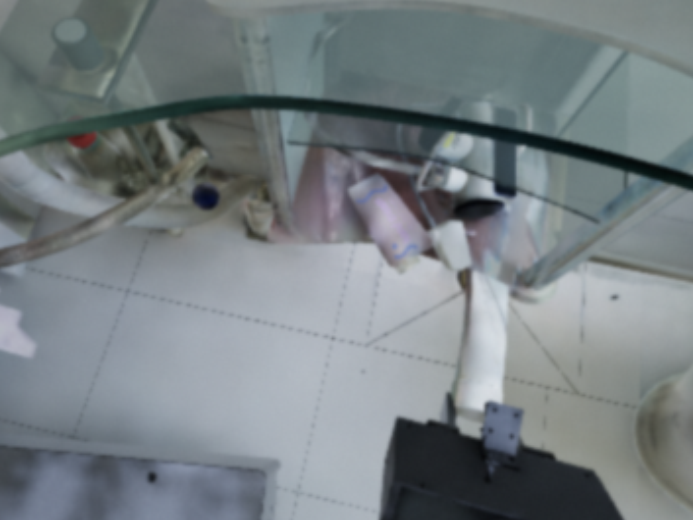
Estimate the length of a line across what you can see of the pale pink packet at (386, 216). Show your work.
Real span ≈ 13.5 cm
Endpoints: (362, 180), (418, 264)
Apparent span = √((418 - 362)² + (264 - 180)²) = 101 px
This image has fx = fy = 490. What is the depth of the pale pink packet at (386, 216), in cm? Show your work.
Depth = focal length · real span / apparent span = 490 · 13.5 / 101 = 65.5 cm
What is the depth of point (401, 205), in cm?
64.9
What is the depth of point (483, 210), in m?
0.632
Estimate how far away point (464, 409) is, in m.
0.460
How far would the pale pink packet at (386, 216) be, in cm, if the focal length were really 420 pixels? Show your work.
Depth = focal length · real span / apparent span = 420 · 13.5 / 101 = 56.1 cm
